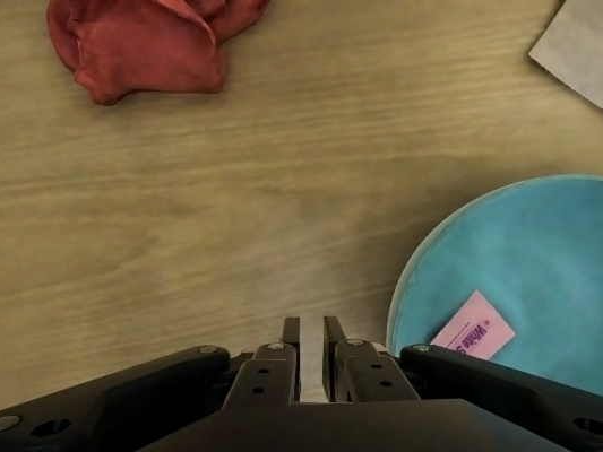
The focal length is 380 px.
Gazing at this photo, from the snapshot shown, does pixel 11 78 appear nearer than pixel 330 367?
No

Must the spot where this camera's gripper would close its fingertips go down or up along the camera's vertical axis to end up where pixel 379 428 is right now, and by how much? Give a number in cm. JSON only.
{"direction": "up", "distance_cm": 3.6}

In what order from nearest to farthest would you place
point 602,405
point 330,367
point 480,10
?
point 602,405 → point 330,367 → point 480,10

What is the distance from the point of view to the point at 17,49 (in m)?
0.24

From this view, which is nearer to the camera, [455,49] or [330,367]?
[330,367]

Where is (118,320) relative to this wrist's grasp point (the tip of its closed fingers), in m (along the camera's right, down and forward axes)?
(-0.124, 0.013, 0.091)

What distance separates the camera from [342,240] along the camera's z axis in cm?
24.6

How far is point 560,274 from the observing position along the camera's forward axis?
0.790ft

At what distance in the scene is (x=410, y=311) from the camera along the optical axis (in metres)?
0.23

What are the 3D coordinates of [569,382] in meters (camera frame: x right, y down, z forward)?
(0.169, 0.099, 0.238)

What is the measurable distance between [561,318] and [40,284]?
0.34 meters

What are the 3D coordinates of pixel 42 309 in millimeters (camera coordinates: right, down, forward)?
(-168, 54, 248)

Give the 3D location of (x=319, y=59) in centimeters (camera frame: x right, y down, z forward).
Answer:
(1.2, -10.7, 24.3)

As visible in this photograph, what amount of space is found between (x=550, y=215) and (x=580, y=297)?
62mm

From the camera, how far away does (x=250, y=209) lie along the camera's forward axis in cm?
24.5

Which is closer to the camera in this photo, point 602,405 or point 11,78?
point 602,405

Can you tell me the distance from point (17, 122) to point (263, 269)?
18.4 cm

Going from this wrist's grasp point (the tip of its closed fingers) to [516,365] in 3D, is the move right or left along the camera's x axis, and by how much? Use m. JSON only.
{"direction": "right", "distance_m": 0.133}

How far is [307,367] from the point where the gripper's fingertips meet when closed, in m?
0.10

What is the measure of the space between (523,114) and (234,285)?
216 millimetres

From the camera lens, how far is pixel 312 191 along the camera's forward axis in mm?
245

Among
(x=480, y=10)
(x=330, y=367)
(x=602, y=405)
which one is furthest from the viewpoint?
(x=480, y=10)

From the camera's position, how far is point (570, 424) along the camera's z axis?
0.217 feet

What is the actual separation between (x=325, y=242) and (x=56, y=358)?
0.628 feet

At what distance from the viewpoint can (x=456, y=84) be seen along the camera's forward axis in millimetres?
243

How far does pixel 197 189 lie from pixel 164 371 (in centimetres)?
16.8

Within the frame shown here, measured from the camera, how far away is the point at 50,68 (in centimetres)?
24.4
